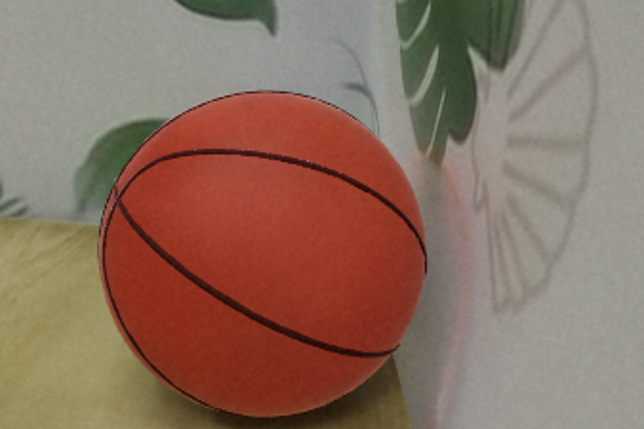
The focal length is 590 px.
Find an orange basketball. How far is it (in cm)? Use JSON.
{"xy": [269, 197], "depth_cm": 17.7}
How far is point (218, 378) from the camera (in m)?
0.183
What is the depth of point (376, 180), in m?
0.192
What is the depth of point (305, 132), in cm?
19.2
